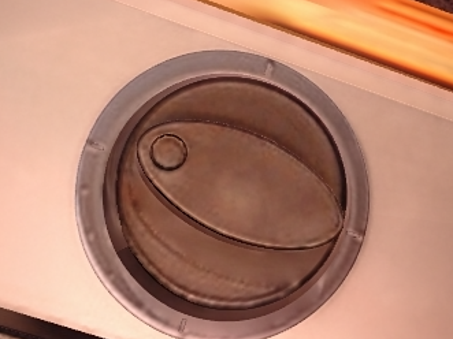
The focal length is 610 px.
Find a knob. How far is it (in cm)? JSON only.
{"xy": [241, 149], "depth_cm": 10.6}
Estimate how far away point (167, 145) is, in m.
0.104
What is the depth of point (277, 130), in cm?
11.8
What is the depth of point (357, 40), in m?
0.149
